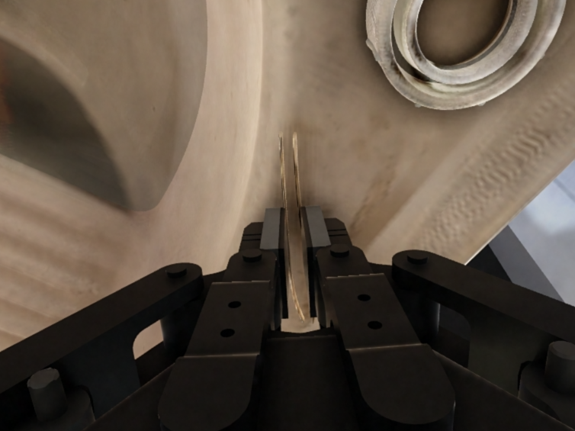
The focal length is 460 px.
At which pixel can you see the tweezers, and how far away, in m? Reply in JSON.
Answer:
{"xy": [282, 168], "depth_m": 0.145}

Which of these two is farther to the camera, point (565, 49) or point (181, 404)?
point (565, 49)

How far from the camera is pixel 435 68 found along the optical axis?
0.399 ft

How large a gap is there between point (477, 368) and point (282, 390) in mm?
47

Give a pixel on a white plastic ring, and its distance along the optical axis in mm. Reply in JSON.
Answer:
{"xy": [525, 33], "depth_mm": 118}

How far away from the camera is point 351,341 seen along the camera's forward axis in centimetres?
7.4

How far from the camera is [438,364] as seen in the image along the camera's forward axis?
0.210 feet

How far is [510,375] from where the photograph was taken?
90 millimetres

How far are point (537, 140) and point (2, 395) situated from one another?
149mm

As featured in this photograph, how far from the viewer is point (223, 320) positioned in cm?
8.2

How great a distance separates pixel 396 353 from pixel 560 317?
3.9cm

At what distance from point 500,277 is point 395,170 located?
210 mm

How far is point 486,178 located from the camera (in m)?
0.151

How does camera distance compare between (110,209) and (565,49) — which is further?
(110,209)

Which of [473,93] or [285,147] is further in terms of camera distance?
[285,147]

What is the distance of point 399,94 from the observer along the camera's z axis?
0.460 ft

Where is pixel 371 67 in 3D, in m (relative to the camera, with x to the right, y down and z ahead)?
(0.025, -0.044, 0.135)

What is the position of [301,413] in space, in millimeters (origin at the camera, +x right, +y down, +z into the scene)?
(2, 29, 68)

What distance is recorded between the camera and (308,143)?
0.148m
